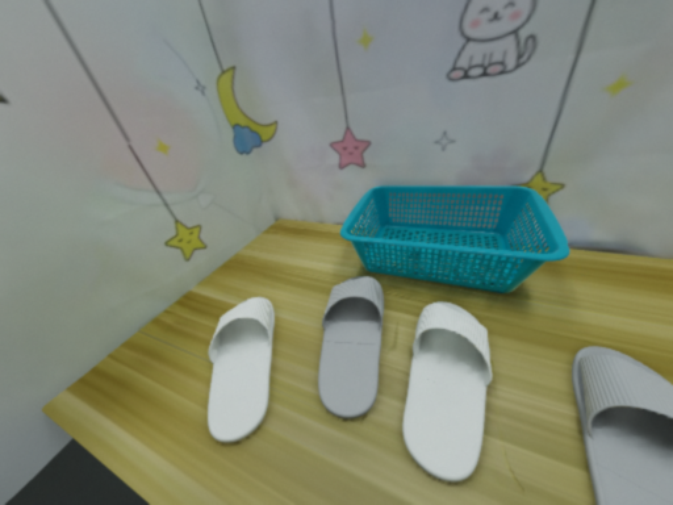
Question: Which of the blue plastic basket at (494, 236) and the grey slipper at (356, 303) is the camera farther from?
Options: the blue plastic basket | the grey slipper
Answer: the blue plastic basket

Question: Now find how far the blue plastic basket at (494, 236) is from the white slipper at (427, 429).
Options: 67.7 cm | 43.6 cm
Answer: 43.6 cm

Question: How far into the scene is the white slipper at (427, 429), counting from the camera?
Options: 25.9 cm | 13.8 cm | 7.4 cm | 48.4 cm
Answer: 25.9 cm

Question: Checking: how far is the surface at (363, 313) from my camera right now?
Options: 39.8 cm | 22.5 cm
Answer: 39.8 cm

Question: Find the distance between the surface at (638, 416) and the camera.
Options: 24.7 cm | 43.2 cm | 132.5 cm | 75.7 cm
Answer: 24.7 cm

